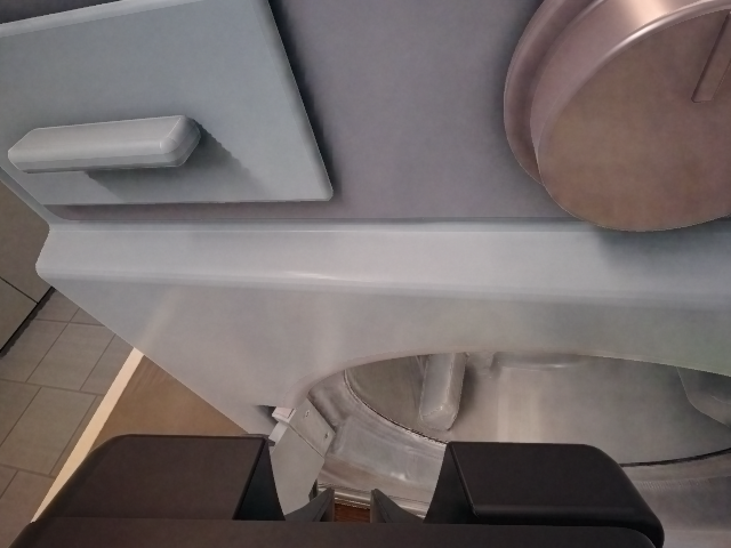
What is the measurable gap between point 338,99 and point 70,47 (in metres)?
0.056

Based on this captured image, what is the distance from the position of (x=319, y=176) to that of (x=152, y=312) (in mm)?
98

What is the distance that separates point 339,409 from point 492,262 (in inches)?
8.47

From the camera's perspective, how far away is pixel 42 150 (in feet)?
0.313

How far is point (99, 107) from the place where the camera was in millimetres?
95

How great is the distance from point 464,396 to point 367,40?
0.335m

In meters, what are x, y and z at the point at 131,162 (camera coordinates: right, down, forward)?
(-0.052, -0.025, 0.091)

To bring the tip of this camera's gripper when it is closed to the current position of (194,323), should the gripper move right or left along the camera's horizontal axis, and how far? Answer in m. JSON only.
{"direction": "left", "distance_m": 0.061}

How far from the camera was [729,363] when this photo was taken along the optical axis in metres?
0.108

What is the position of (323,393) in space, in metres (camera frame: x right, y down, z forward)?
(-0.027, 0.078, 0.267)

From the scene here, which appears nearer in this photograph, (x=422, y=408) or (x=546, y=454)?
(x=546, y=454)

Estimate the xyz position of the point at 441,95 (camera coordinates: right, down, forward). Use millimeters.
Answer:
(15, -35, 81)

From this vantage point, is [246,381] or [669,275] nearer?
[669,275]

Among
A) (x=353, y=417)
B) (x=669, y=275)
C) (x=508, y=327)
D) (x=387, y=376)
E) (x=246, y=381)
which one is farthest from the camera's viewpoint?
(x=387, y=376)

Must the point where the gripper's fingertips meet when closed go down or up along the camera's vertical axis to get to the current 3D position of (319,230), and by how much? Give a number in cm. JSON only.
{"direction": "up", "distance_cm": 9.4}

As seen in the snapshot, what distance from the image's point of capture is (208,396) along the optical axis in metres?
0.236

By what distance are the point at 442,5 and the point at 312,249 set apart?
2.82 inches

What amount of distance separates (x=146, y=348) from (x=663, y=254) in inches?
7.89

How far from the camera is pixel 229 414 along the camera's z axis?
0.854ft

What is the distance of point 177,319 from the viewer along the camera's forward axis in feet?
0.514

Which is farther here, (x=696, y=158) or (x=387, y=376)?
(x=387, y=376)

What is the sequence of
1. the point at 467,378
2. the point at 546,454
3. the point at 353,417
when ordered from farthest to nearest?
the point at 467,378 > the point at 353,417 > the point at 546,454

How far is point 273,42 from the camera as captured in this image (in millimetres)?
75

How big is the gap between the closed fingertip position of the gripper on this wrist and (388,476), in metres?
0.193

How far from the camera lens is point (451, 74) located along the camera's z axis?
7.7cm

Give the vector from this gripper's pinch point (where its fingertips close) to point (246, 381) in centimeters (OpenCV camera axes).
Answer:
(-5.4, -2.8, 5.4)

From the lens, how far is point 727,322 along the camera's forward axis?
96mm
